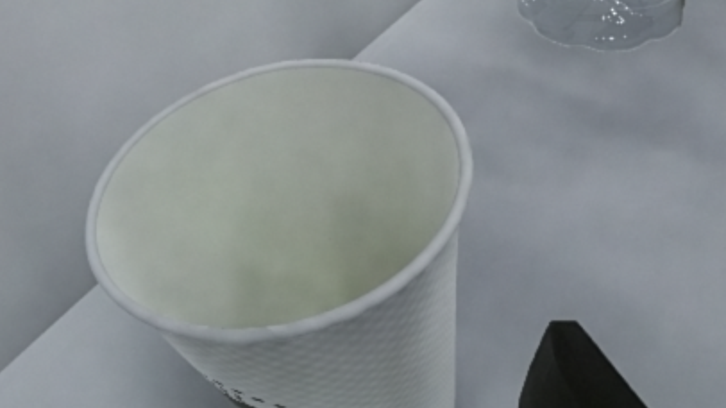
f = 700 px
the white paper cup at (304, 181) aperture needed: 9.6 centimetres.
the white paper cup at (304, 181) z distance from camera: 20.3 centimetres.
